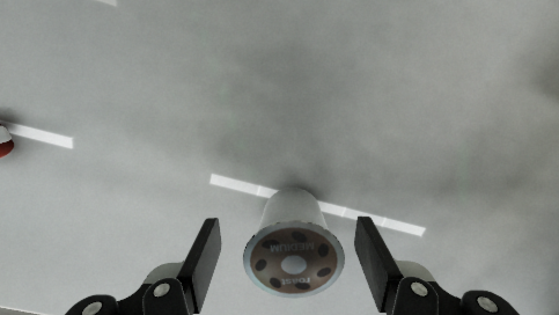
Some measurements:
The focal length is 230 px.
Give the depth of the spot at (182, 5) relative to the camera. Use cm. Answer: 11.4
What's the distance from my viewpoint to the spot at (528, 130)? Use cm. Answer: 13.0
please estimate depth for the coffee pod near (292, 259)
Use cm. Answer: 11.6
